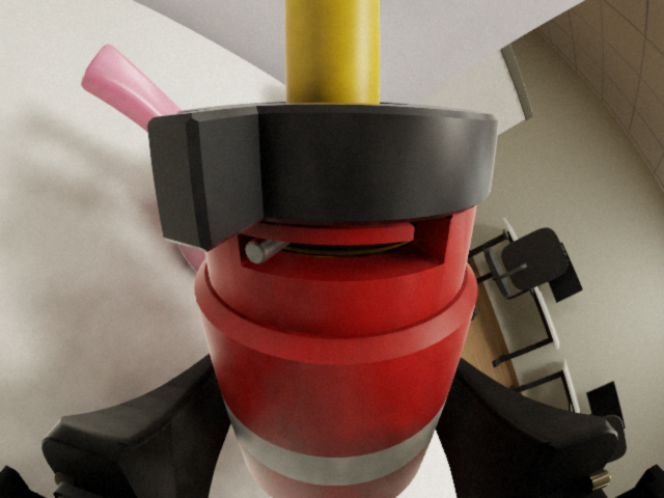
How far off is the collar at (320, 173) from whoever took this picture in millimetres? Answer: 42 mm.
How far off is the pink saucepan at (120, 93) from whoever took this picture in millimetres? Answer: 102 mm.
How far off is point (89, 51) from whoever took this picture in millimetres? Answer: 164 mm.
